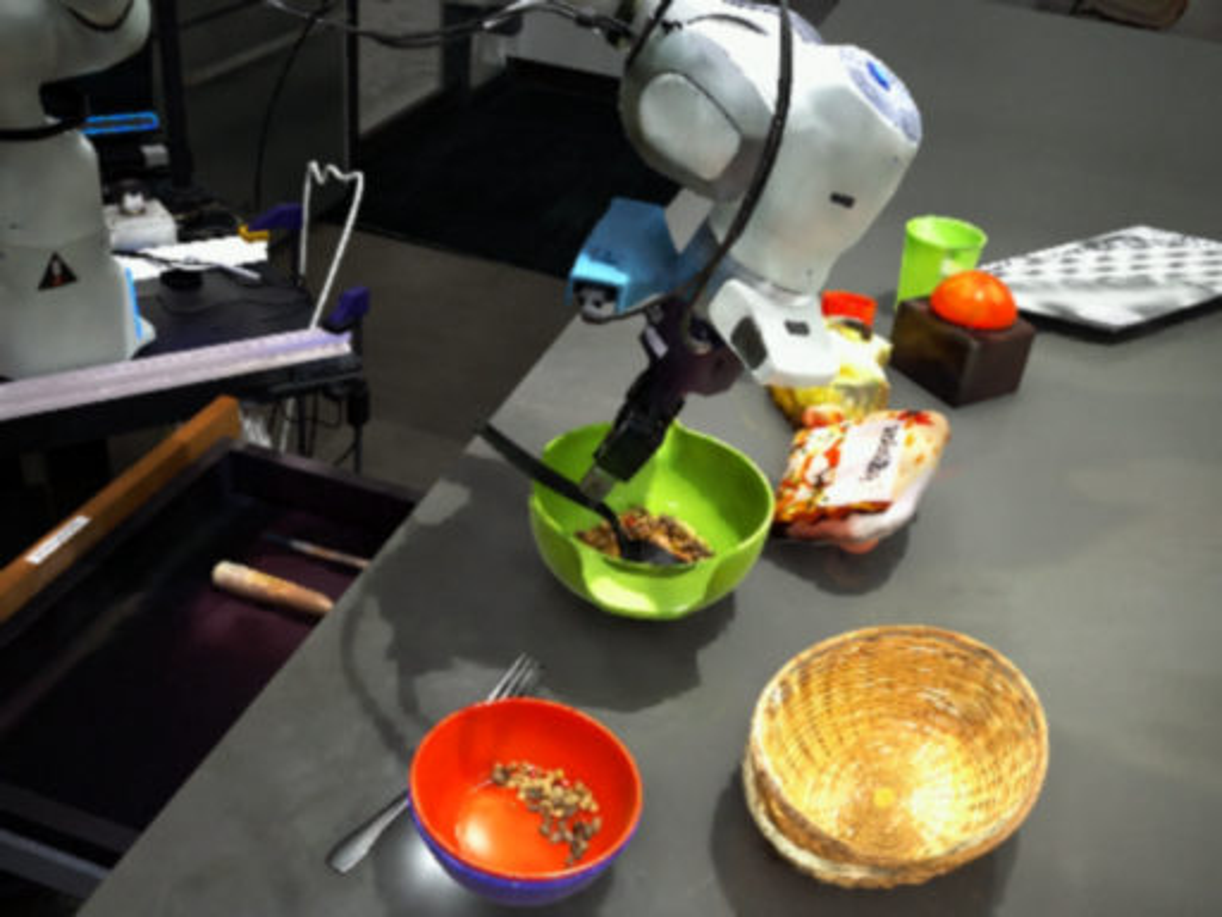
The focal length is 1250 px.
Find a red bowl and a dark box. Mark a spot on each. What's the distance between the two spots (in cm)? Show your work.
Red bowl: at (562, 739), depth ≈ 80.7 cm
Dark box: at (982, 340), depth ≈ 125.1 cm
Difference across the image ≈ 50.1 cm
Depth difference = 125.1 − 80.7 = 44.4 cm
Straight-line distance = √(difference across the image² + depth difference²) = √(50.1² + 44.4²) = 66.9 cm
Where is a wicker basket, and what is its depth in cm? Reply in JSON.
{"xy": [869, 760], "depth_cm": 84.5}
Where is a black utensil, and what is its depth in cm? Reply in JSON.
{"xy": [511, 452], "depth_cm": 94.4}
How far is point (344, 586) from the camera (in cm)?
114.0
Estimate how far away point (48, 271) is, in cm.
119.0
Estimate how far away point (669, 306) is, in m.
0.83
